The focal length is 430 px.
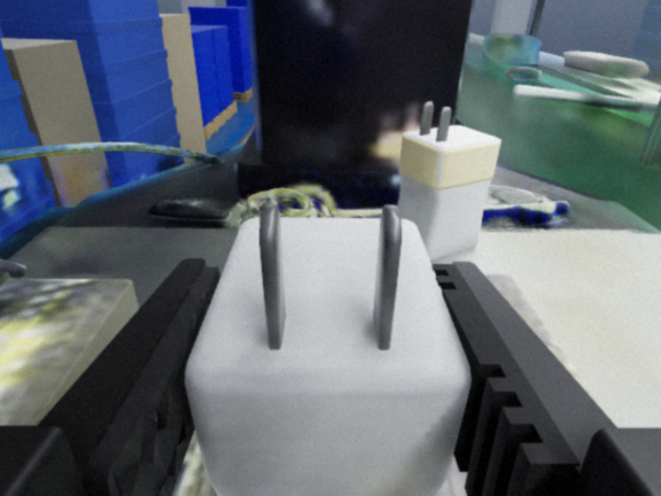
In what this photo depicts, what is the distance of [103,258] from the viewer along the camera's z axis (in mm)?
228

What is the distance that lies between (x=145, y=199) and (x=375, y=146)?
0.178 metres

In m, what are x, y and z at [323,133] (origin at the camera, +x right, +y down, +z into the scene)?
(-0.005, -0.078, 0.289)

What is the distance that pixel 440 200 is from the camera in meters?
0.212

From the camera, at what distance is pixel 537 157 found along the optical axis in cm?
94.8

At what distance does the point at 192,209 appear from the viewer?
0.298 metres

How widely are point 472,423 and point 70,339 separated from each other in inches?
2.87

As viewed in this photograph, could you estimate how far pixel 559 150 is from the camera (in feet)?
3.272

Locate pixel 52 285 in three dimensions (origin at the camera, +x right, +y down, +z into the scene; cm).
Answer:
(-6.2, 0.8, 9.5)

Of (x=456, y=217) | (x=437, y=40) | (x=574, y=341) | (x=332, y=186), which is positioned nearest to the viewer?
(x=574, y=341)

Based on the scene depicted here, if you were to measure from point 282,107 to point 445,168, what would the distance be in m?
0.128

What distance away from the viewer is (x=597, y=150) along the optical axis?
100.4 cm

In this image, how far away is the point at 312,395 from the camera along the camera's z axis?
4.6cm

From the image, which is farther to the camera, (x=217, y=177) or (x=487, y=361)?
(x=217, y=177)

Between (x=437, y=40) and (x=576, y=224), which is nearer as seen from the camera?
(x=437, y=40)

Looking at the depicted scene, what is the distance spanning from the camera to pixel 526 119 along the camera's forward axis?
1.263 metres

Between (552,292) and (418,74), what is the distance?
15.6 centimetres
